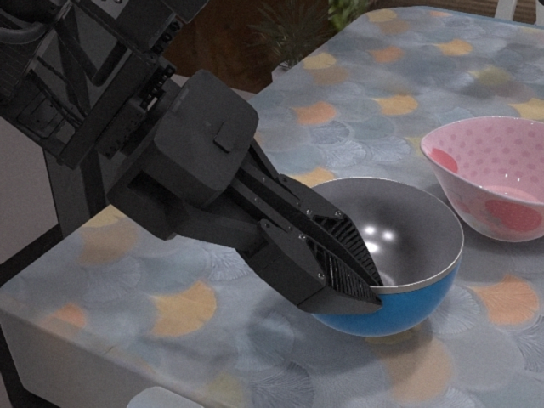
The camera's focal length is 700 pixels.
the spot at [138, 128] distance from lens (centimetres) ... 36.8
the spot at [398, 352]-to-spot at [65, 66] depth gap (centimetres) ... 45.0
measured depth of the spot at [91, 272] (centimetres) ... 55.7
